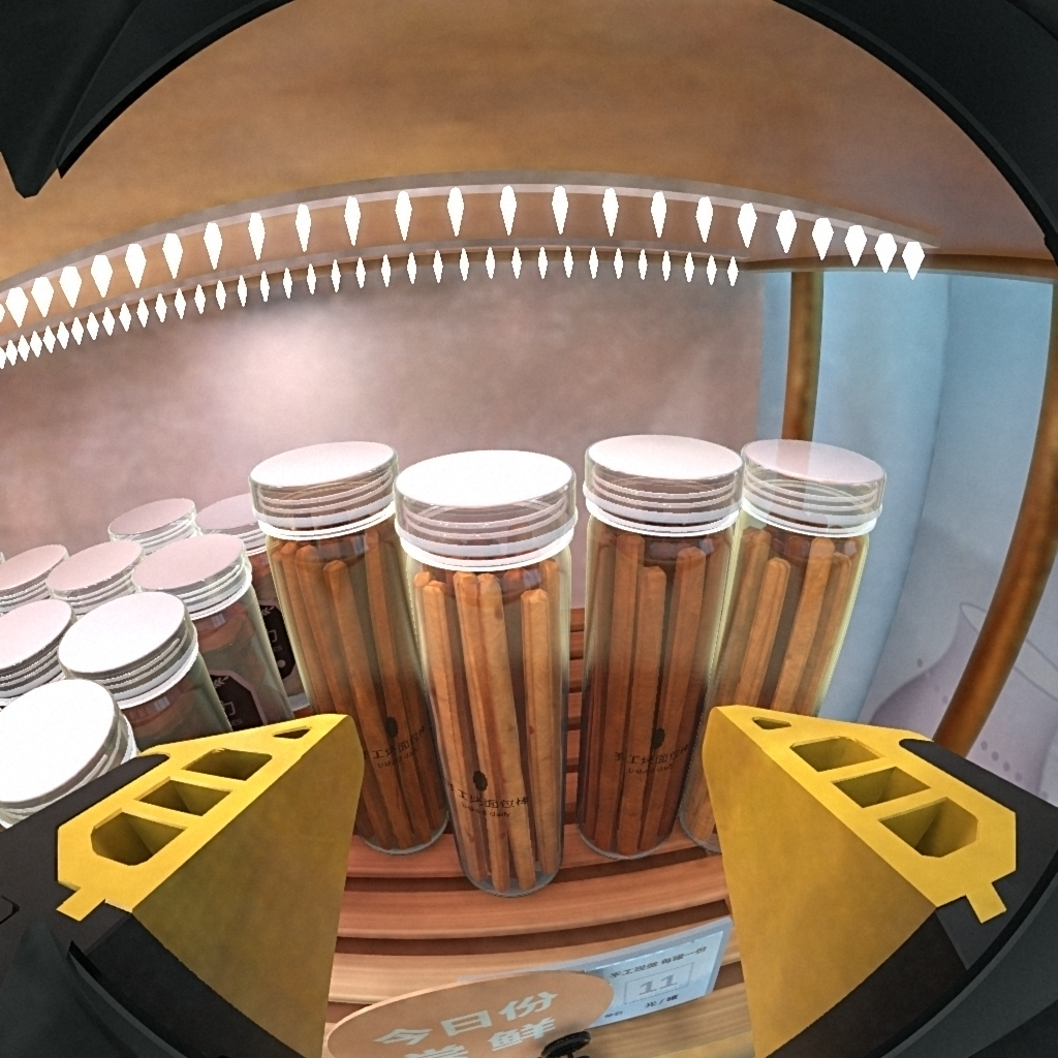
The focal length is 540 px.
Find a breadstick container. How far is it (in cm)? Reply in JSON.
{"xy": [668, 571], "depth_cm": 16.8}
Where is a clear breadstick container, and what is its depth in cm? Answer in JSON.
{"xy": [494, 663], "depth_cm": 15.8}
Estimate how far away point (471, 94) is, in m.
0.07
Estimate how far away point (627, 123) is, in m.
0.09
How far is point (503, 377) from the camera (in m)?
0.41
